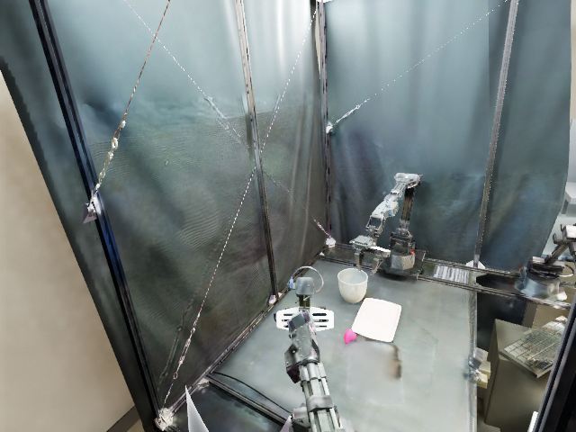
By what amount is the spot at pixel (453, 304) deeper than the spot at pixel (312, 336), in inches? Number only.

21.8

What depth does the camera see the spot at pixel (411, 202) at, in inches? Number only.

52.6

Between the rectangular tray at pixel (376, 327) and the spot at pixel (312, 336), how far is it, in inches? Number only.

22.7

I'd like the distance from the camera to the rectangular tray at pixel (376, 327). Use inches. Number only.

42.6

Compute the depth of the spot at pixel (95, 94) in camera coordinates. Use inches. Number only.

23.6

